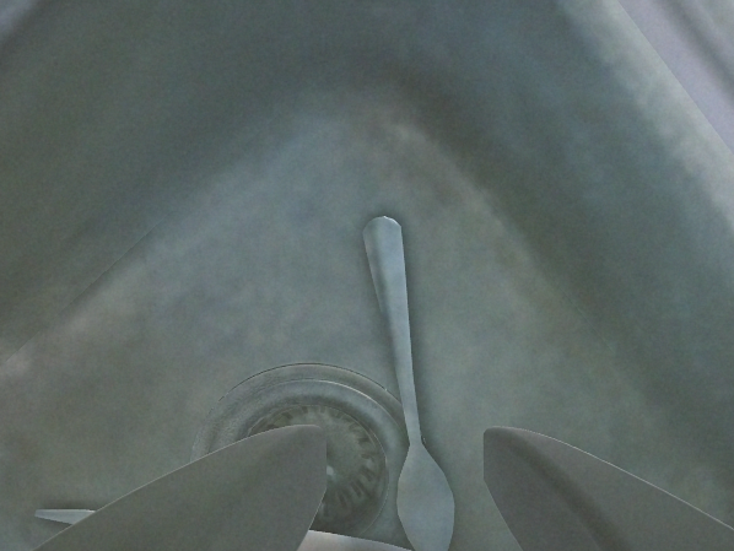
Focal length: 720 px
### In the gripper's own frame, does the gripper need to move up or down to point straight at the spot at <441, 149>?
Move the gripper up.

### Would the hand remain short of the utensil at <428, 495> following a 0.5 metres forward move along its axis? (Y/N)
N

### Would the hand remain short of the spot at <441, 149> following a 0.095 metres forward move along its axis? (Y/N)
Y

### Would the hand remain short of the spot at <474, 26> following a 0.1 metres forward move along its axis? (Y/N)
N

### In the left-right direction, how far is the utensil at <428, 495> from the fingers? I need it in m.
Close to 0.019 metres to the right.

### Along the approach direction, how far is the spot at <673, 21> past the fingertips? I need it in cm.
It's 1.7 centimetres.

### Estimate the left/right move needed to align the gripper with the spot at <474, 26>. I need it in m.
About 0.023 metres to the right.

